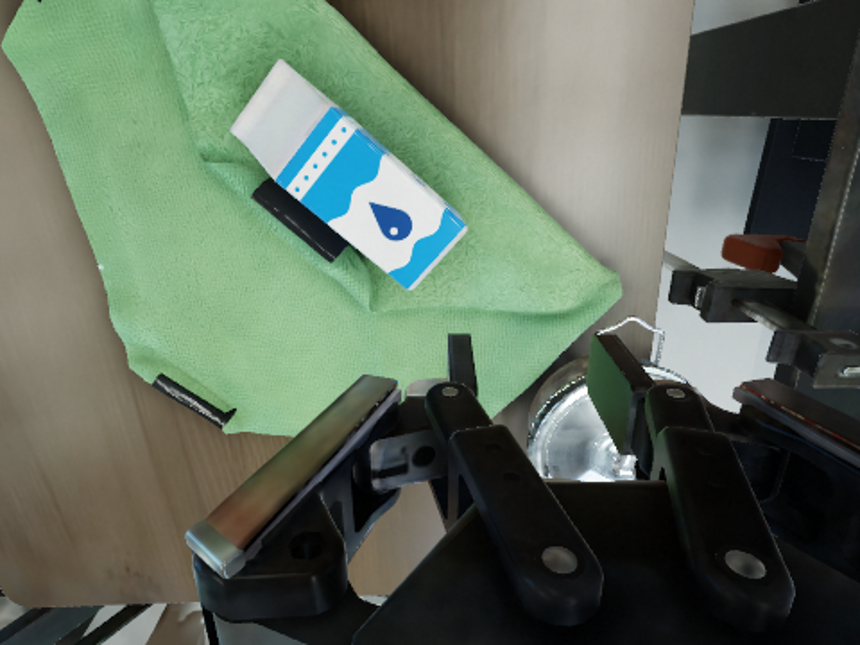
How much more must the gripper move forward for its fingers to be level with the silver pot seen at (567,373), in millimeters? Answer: 100
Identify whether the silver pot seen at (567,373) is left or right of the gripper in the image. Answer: right
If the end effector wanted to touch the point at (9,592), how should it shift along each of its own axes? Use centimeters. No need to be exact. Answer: left 34, down 25 and forward 10
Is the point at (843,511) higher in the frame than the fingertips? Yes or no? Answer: no
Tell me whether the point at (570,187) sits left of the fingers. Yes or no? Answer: no
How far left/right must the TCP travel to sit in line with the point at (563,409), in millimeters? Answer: right 37
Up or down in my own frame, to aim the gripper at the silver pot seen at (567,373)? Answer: down
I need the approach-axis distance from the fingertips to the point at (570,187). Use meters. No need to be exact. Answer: 0.11
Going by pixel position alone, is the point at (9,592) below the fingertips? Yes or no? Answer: yes
